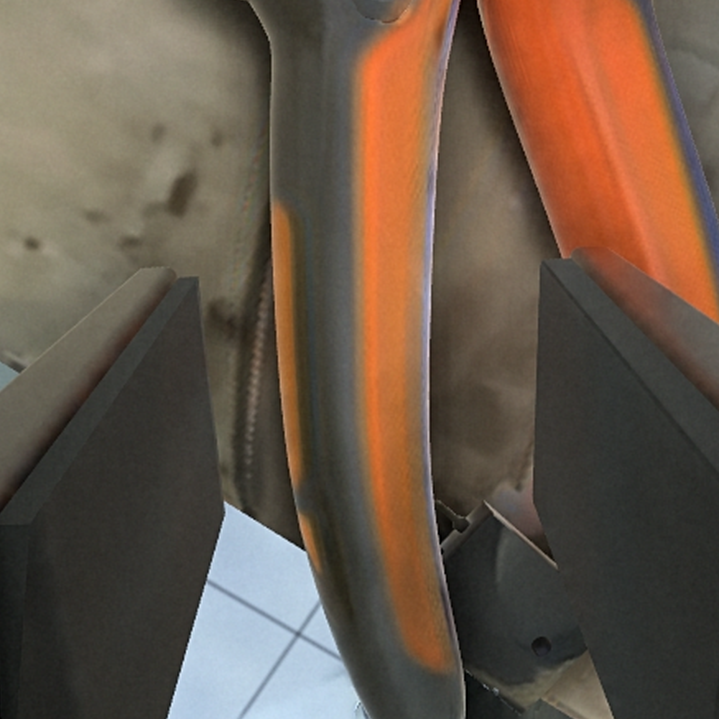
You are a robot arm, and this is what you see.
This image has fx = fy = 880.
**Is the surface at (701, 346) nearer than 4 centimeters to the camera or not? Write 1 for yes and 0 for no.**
0

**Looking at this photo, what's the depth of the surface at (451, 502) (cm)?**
12.7

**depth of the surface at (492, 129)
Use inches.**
4.7

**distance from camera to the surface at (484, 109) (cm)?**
11.9

